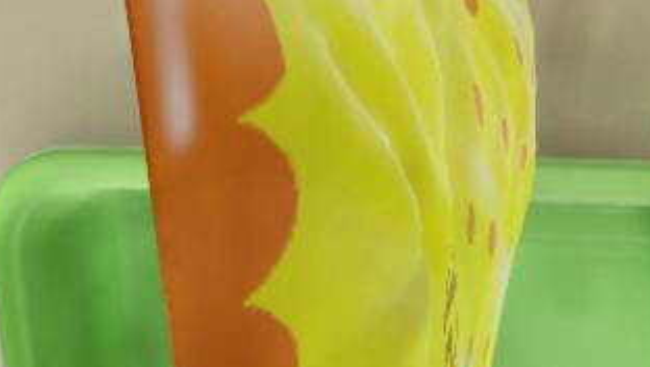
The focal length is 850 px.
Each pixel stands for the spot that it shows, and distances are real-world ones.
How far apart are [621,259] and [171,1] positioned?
243 millimetres

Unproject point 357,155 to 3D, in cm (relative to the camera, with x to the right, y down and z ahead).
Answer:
(0.2, -0.2, 5.1)

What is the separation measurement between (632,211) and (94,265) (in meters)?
0.17

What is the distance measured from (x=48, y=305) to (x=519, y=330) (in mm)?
146

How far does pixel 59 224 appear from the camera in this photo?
0.25 m

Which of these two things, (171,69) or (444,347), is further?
(444,347)

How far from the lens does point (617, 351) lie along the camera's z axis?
0.882ft

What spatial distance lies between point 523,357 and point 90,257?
0.14 m

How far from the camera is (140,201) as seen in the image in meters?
0.28

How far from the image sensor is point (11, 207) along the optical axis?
0.23 m

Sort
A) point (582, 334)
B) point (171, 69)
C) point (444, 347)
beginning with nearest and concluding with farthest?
1. point (171, 69)
2. point (444, 347)
3. point (582, 334)

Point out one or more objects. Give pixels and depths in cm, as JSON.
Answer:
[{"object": "yellow snack bag", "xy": [340, 249], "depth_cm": 5.1}]

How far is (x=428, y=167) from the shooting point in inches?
2.59

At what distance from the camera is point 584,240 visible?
0.26 m

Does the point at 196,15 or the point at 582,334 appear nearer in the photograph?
the point at 196,15

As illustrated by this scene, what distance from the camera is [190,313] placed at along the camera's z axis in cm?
4.5

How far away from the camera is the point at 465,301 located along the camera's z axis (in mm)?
90

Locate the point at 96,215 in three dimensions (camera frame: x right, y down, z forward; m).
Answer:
(-0.071, 0.010, 0.264)
